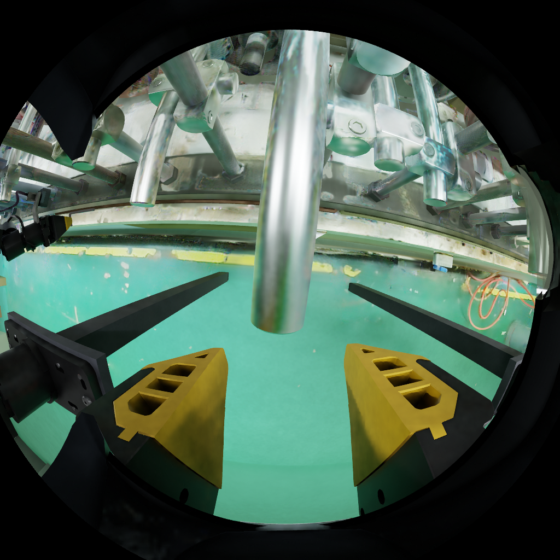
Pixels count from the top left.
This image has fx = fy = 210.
**Please determine whether the grey metal cylinder at (286, 266) is closer to the camera than the spot at pixel (390, 467).**
no

**Please determine whether the spot at pixel (177, 293) is closer to the camera than the spot at pixel (450, 408).**
no

**Please determine whether the spot at pixel (164, 306) is closer to the camera than the spot at pixel (120, 332).**
no

**Please determine whether the spot at pixel (205, 379) is closer to the camera than the spot at pixel (135, 322).**
yes

**I need the actual distance from the grey metal cylinder at (286, 266) to the spot at pixel (164, 306), not the on-screen one. Reply in plain English.**
Around 383 mm, point to point.

